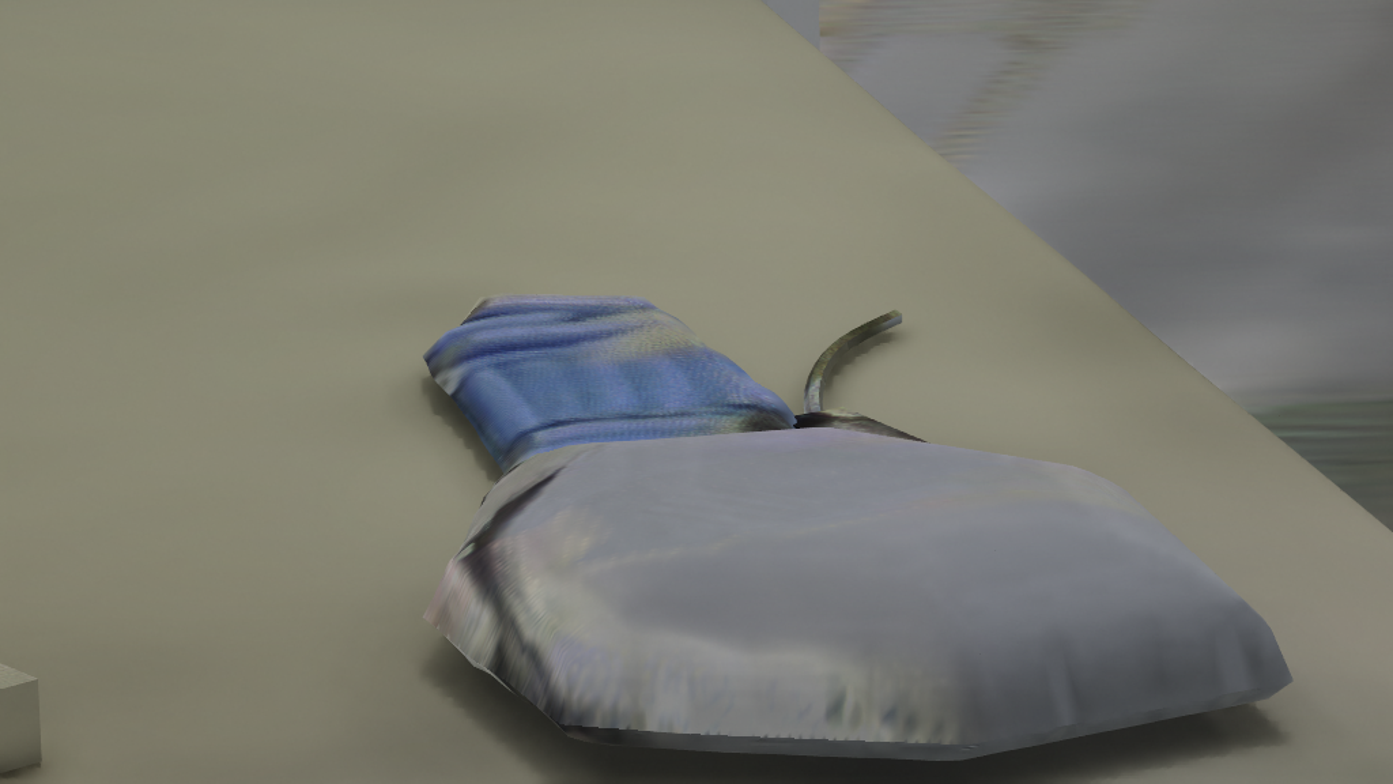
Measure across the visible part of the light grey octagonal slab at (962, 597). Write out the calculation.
True size ~ 19.8 cm
Edge pixels: (442, 576), (1254, 609)
Size in pixels = sqrt((1254 - 442)**2 + (609 - 576)**2) = 813 px
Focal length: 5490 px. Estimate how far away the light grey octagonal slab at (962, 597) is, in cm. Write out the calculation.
Distance = focal length * true size / size in pixels = 5490 * 19.8 / 813 = 133.7 cm
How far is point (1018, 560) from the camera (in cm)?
131.0
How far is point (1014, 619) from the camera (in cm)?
128.9
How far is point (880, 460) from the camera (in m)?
1.378
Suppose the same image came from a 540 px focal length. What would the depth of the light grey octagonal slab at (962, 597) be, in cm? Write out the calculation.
Distance = focal length * true size / size in pixels = 540 * 19.8 / 813 = 13.2 cm
